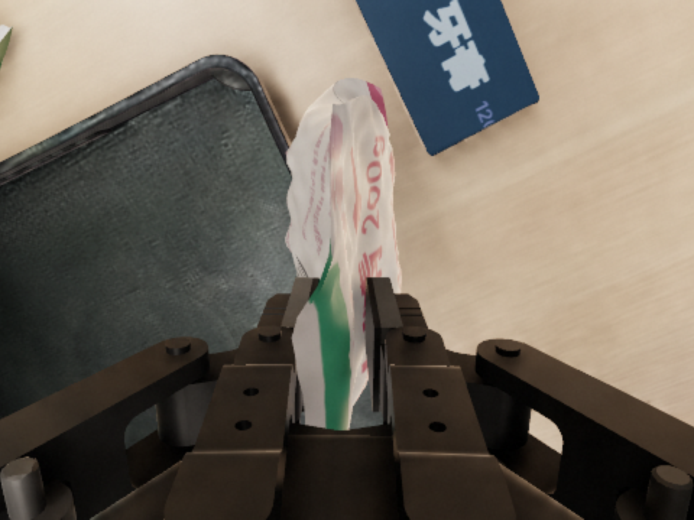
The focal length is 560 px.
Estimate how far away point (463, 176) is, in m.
0.304
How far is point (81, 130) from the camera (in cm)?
26.7
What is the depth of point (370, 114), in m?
0.146
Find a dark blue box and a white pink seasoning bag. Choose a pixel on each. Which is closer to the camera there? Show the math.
Dark blue box: pixel (470, 54), depth: about 24.8 cm
White pink seasoning bag: pixel (330, 353), depth: about 10.4 cm
Compare the depths: 10.4 < 24.8
Closer: white pink seasoning bag
